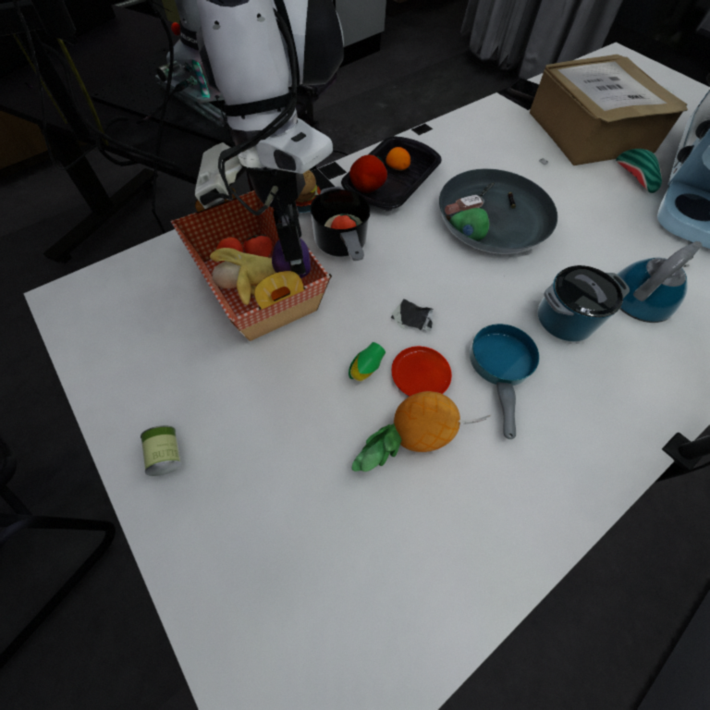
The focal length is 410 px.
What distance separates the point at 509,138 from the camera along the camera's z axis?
3.483 ft

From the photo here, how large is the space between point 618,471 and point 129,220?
2.143 m

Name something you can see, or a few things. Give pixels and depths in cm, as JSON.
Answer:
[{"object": "large red plush tomato", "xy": [373, 166], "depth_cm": 86.6}, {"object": "brown cardboard box", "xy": [597, 105], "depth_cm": 93.6}, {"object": "orange pineapple plush", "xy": [434, 419], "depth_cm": 57.9}]

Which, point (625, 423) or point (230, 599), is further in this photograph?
point (625, 423)

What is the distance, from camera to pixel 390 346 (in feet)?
2.402

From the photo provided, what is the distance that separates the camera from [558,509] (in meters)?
0.598

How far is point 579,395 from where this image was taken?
692 mm

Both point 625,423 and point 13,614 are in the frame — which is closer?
point 625,423

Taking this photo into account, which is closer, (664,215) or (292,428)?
(292,428)

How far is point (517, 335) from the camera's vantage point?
73.4cm

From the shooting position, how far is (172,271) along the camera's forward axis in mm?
807

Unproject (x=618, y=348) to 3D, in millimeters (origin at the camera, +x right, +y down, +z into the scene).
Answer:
(476, -13, 742)

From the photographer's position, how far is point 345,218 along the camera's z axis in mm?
808

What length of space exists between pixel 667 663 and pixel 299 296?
1360 mm

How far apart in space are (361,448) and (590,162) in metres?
0.925

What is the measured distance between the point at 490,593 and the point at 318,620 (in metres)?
0.227

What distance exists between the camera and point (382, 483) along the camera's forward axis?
0.610m

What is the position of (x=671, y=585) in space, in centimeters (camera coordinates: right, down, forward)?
(95.0, 69.2, 123.1)
